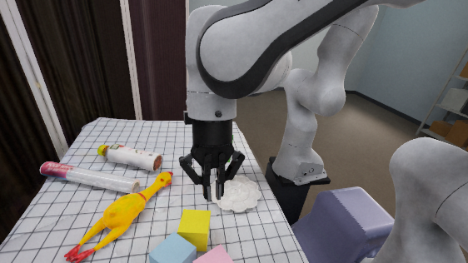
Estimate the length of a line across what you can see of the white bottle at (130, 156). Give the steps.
Physical size ≈ 21.2 cm
Edges: (102, 150), (161, 163)
Size in the image = √((161 − 102)² + (163 − 150)²) = 60 px
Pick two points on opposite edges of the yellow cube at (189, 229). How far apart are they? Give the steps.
Physical size ≈ 7.3 cm
Edges: (178, 228), (208, 231)
Size in the image = √((208 − 178)² + (231 − 228)²) = 30 px
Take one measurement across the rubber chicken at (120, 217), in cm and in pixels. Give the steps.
Physical size ≈ 7.3 cm
Edges: (108, 206), (129, 226)
Size in the image = √((129 − 108)² + (226 − 206)²) = 29 px
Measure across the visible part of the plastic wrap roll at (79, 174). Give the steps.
Physical size ≈ 30.2 cm
Edges: (40, 167), (139, 187)
Size in the image = √((139 − 40)² + (187 − 167)²) = 101 px
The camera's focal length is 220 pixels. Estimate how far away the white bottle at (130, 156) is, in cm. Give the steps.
Distance from the camera = focal length × physical size ÷ size in the image = 220 × 21.2 ÷ 60 = 77.7 cm
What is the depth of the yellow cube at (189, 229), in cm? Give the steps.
Distance from the camera = focal length × physical size ÷ size in the image = 220 × 7.3 ÷ 30 = 53.5 cm
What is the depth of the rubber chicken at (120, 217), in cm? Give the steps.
Distance from the camera = focal length × physical size ÷ size in the image = 220 × 7.3 ÷ 29 = 55.4 cm
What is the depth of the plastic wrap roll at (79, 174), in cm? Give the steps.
Distance from the camera = focal length × physical size ÷ size in the image = 220 × 30.2 ÷ 101 = 65.8 cm
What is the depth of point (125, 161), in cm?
76.2
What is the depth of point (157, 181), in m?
0.696
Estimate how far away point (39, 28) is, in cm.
78.5
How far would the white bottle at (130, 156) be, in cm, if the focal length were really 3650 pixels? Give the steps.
Distance from the camera = focal length × physical size ÷ size in the image = 3650 × 21.2 ÷ 60 = 1289.7 cm
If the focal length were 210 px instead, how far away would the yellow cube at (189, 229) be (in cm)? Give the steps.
Distance from the camera = focal length × physical size ÷ size in the image = 210 × 7.3 ÷ 30 = 51.1 cm
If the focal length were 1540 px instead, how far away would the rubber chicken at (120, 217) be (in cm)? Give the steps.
Distance from the camera = focal length × physical size ÷ size in the image = 1540 × 7.3 ÷ 29 = 387.7 cm
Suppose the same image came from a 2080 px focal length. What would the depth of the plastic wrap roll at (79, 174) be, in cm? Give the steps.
Distance from the camera = focal length × physical size ÷ size in the image = 2080 × 30.2 ÷ 101 = 621.9 cm
